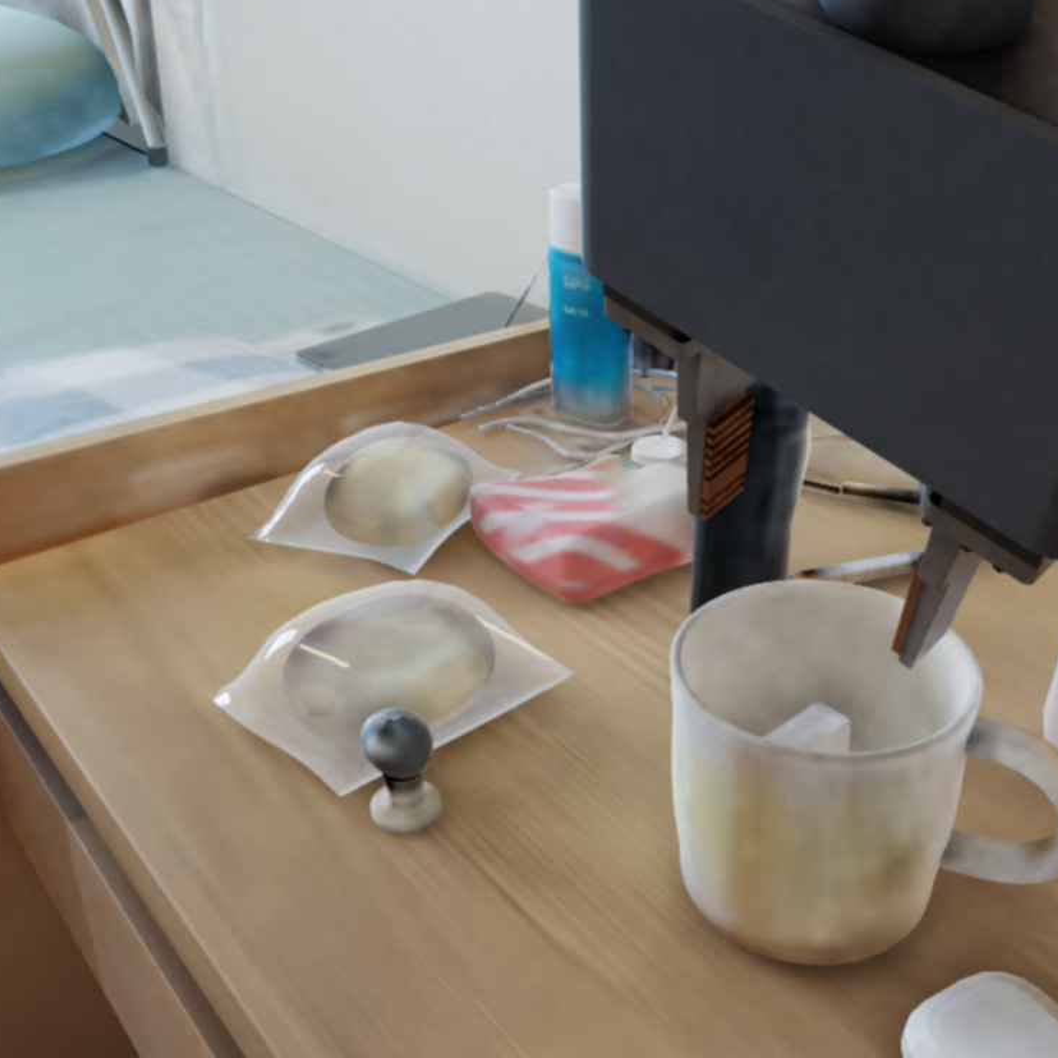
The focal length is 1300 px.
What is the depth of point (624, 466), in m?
0.600
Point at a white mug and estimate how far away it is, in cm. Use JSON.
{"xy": [834, 831], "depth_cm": 34.3}
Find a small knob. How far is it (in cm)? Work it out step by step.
Pixel: (411, 739)
Edges: (392, 707), (409, 830)
Apparent size = sqrt((409 - 392)**2 + (830 - 707)**2) = 124 px
Physical size ~ 4.1 cm
Depth = focal length * physical size / apparent size = 1300 * 4.1 / 124 = 43.0 cm
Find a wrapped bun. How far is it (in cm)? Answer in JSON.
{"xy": [316, 664], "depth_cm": 44.7}
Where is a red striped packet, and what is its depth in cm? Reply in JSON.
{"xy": [587, 542], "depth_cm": 53.9}
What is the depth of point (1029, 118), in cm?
20.1
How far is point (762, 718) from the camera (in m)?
0.424
